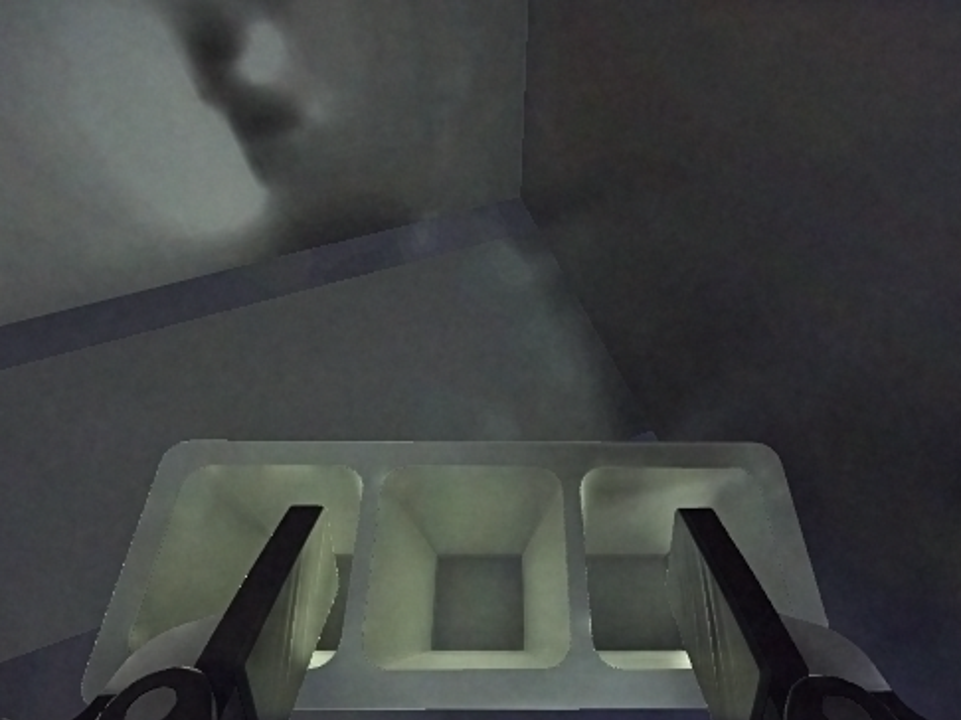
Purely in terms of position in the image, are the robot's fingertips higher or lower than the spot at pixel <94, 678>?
higher
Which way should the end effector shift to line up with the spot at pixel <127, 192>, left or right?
left
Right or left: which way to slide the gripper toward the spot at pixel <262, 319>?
left
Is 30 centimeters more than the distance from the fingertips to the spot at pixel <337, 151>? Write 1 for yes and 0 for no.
1
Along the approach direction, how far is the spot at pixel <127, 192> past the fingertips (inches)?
about 3.8 inches
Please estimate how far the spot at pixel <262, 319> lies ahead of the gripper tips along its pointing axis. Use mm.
about 105 millimeters
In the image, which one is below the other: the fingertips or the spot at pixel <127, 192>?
the fingertips
